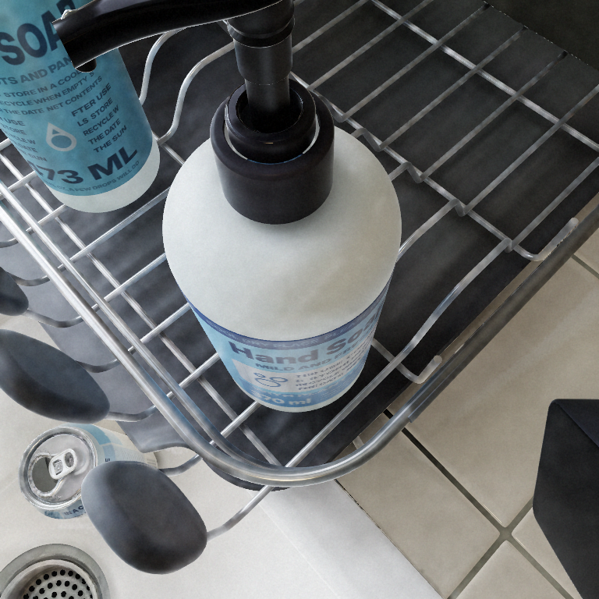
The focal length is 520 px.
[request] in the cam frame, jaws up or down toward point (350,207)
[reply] up
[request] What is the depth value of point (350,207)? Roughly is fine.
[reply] 13 cm
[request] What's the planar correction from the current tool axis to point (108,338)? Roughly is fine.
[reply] left 6 cm, down 2 cm
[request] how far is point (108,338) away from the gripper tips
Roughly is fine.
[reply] 10 cm
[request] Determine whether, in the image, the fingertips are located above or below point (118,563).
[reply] above
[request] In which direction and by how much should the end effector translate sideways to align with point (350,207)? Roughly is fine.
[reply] right 2 cm
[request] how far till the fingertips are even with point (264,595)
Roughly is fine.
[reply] 25 cm
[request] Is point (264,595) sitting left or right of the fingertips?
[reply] left
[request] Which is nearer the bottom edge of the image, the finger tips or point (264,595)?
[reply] point (264,595)
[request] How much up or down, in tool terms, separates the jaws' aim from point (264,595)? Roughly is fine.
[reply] down 31 cm
